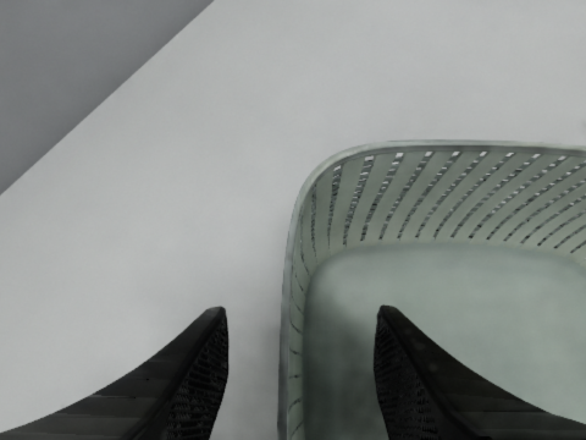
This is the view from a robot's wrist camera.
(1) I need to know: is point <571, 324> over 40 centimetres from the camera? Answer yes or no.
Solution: No
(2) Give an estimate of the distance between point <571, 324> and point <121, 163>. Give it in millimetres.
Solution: 271 millimetres
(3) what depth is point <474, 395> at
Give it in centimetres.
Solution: 7.3 centimetres
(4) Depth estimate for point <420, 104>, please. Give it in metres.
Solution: 0.264 metres
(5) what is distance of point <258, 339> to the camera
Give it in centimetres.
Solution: 20.3 centimetres
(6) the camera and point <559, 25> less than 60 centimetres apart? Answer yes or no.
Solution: Yes
